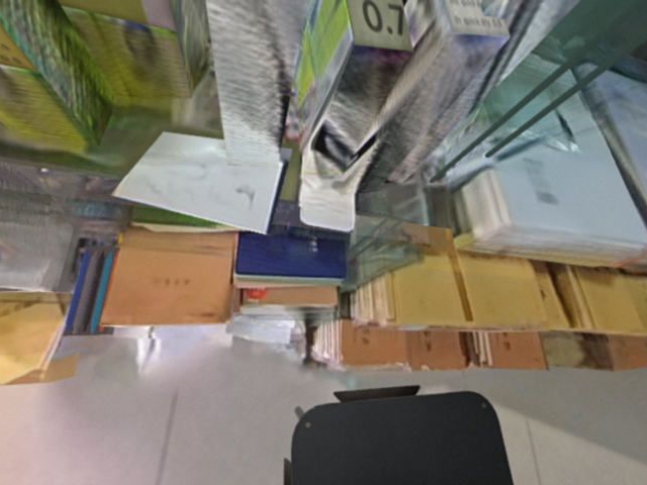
Q1. Now determine: the white paper @ <144, 182> or the slim grey carton @ <441, 31>, which is farther from the camera?
A1. The white paper.

Q2. What is the distance between the slim grey carton @ <441, 31> and the white paper @ <144, 182>, measured point to point? Round it.
A2. 22 cm.

Q3. distance camera point <258, 181>
Round it.
A3. 23 cm.

